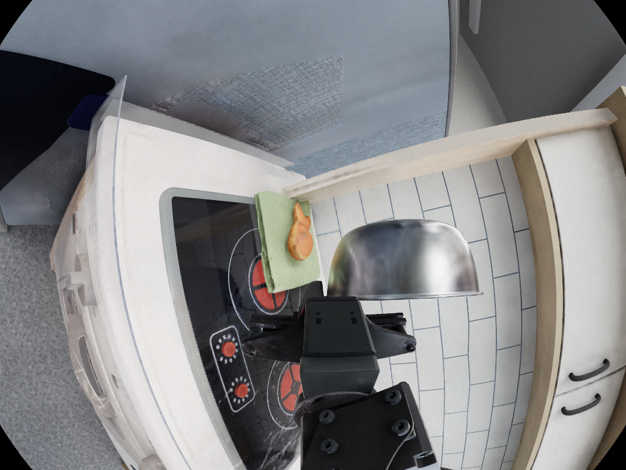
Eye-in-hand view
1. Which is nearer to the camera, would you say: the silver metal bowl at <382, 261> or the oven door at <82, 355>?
The silver metal bowl
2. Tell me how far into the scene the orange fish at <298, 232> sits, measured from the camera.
Around 254 mm
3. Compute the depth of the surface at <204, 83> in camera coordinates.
Around 214 mm
